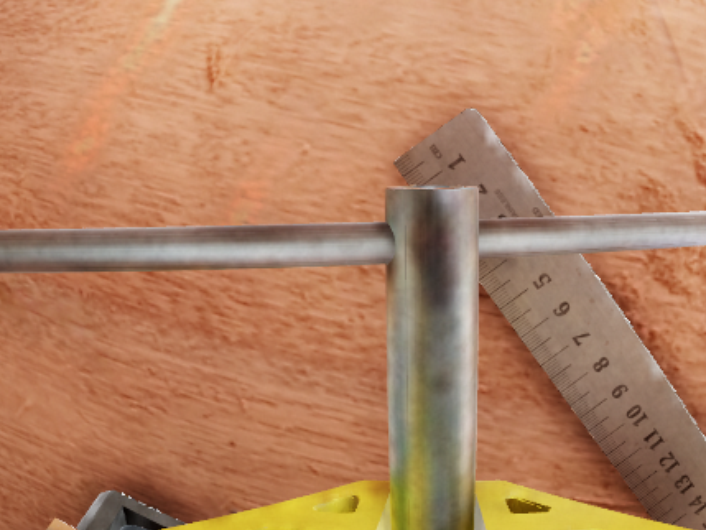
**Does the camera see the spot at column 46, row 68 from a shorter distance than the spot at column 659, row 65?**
No

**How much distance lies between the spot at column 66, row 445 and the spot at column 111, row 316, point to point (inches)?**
2.0 in

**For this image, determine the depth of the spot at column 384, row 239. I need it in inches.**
2.9 in

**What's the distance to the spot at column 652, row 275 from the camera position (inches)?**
6.5 in

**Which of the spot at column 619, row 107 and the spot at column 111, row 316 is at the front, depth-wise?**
The spot at column 619, row 107

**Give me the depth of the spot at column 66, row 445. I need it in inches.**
7.6 in

